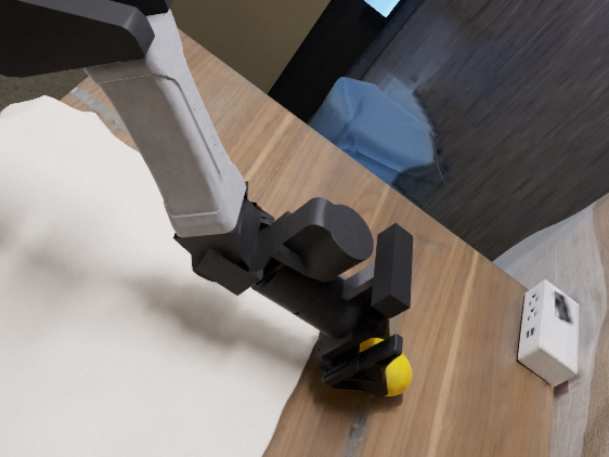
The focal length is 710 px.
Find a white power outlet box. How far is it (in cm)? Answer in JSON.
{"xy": [552, 351], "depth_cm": 96.0}
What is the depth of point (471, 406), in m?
0.885
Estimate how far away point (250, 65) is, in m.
2.281
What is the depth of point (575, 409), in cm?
93.8
